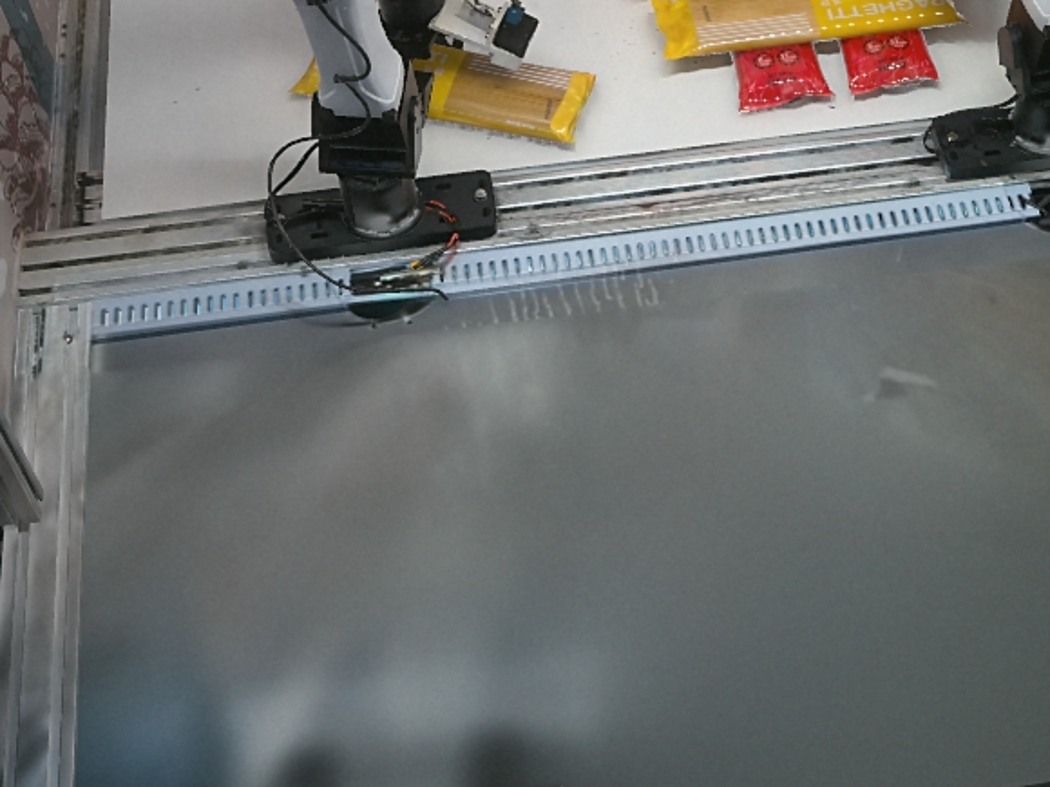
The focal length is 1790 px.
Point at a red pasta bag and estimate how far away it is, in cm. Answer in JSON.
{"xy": [900, 49], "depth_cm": 171.9}
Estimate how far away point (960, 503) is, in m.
1.440
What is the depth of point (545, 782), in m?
1.289
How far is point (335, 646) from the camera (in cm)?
135.4
